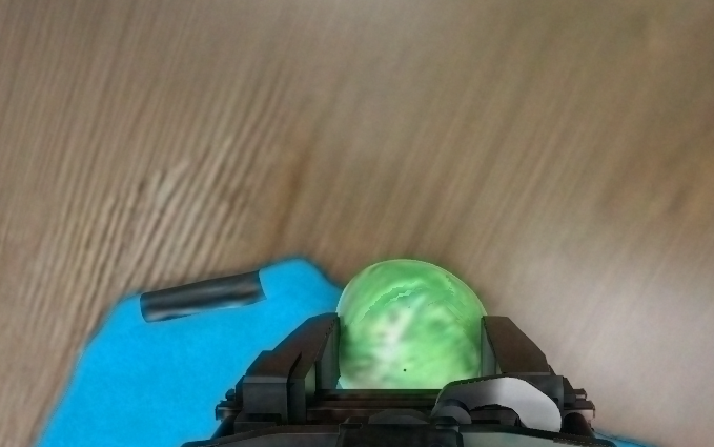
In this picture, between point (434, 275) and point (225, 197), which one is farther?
point (225, 197)

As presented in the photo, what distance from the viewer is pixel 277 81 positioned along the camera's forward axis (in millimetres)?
196

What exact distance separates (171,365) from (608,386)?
0.191 meters

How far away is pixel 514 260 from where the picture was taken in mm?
194

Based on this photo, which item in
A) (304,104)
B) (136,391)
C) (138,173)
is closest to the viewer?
(304,104)

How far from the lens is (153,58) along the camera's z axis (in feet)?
0.670

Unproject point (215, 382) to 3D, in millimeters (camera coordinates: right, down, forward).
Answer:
(-61, 69, 228)

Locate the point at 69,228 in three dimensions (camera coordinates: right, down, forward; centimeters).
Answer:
(-12.2, 0.1, 22.8)

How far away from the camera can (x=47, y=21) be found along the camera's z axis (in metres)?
0.209

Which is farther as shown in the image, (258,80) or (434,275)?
(258,80)

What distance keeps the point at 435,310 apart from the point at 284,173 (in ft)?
0.282

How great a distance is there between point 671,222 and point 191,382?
8.52 inches

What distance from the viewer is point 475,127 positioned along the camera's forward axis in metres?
0.185

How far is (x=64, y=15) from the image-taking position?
20.7 centimetres

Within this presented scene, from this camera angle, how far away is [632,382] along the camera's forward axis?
19.5 centimetres

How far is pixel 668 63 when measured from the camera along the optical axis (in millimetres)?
165

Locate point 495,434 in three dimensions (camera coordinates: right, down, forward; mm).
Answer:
(32, 48, 109)

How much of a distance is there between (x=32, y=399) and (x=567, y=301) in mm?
247

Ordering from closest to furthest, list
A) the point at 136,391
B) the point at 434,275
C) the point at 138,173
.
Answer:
the point at 434,275 → the point at 138,173 → the point at 136,391

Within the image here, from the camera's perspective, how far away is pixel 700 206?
17.4 cm

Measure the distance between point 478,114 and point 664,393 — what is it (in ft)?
0.470

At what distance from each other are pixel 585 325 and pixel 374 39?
146 mm

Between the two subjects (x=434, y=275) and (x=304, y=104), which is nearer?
(x=434, y=275)
